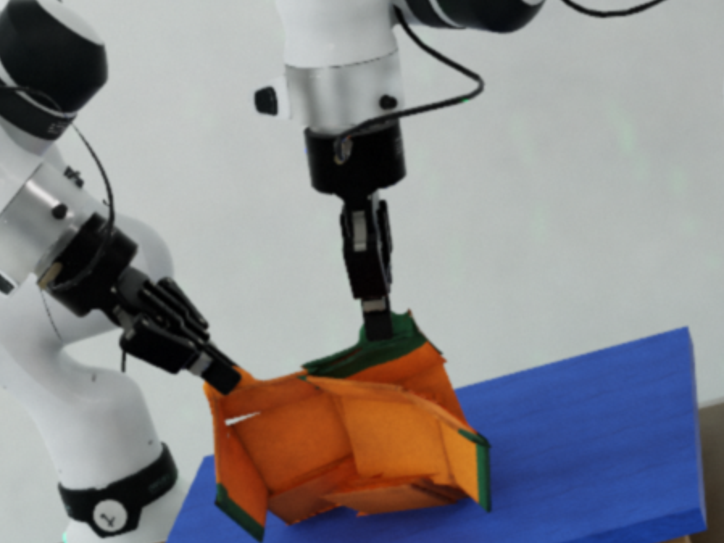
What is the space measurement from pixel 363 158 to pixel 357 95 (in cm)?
5.1

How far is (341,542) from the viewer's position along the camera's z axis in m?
2.118

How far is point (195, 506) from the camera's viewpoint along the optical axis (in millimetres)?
2323

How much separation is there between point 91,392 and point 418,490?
628 mm

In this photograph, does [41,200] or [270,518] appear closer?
[41,200]

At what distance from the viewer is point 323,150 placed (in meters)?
1.966

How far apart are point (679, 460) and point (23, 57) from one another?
0.610m

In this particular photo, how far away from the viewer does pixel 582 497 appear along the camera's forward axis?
204.2 cm

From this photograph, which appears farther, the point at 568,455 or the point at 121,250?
the point at 568,455

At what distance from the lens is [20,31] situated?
2036mm

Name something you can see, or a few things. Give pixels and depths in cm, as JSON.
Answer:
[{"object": "board", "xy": [637, 468], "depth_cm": 206.4}, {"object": "shirt", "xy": [337, 448], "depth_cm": 212.0}]

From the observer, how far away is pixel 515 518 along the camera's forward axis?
2.045 metres

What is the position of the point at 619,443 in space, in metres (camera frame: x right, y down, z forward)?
(0.213, 0.143, 2.131)

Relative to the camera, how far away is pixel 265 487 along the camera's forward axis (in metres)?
2.132

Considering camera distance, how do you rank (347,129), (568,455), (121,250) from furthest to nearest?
(568,455), (121,250), (347,129)

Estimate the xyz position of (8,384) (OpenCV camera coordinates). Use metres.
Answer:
(-0.355, 0.114, 2.603)

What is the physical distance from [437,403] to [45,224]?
336 mm

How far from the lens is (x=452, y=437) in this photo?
2026mm
